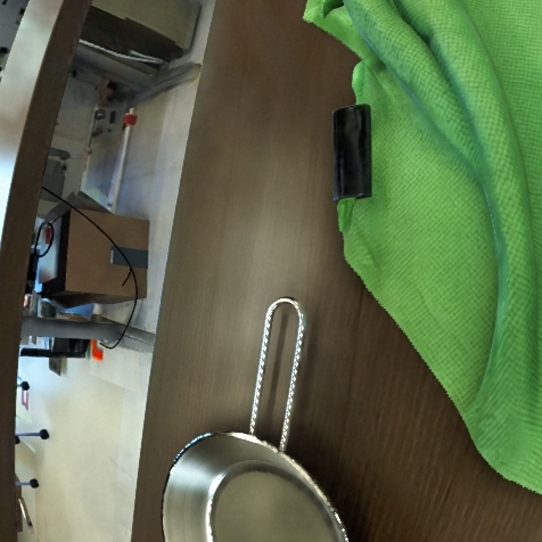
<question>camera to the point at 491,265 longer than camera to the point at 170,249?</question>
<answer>no</answer>
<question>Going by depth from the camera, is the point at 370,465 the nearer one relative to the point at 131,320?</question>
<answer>yes</answer>
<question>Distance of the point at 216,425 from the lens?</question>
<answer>Around 23.8 cm.</answer>
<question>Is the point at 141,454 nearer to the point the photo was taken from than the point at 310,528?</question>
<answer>no</answer>
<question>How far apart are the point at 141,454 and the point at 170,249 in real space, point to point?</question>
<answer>My estimate is 15.5 cm.</answer>
